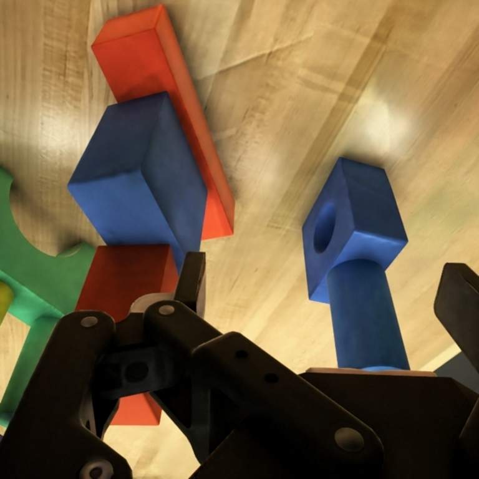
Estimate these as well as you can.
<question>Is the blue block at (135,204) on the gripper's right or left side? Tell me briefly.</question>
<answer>Looks like left.</answer>
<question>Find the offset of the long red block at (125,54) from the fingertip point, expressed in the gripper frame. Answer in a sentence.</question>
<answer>Head 91 millimetres to the left, 74 millimetres up and 94 millimetres forward.</answer>
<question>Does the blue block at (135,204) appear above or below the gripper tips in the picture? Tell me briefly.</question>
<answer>The blue block at (135,204) appears above the gripper tips in the picture.</answer>
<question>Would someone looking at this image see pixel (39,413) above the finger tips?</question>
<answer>No.</answer>
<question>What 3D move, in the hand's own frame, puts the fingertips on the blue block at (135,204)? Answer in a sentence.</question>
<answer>Go 79 millimetres to the left, 11 millimetres up and 37 millimetres forward.</answer>
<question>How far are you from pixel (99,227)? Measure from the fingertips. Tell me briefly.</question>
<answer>About 108 millimetres from pixel (99,227).</answer>
